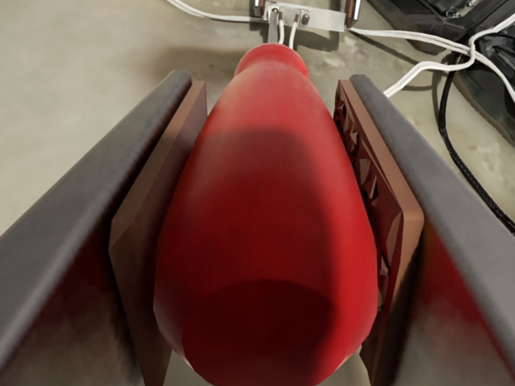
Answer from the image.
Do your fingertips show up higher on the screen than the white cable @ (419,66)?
No.
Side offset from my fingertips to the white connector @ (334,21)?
It's 4.2 centimetres right.
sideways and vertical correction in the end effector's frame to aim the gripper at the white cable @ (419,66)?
Shift 10.0 centimetres right and 3.9 centimetres down.
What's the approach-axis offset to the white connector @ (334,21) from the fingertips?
Approx. 23.0 centimetres.
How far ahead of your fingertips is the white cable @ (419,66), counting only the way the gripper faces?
I'd say 20.9 centimetres.
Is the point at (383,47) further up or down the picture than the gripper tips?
In the picture, the point at (383,47) appears further up.
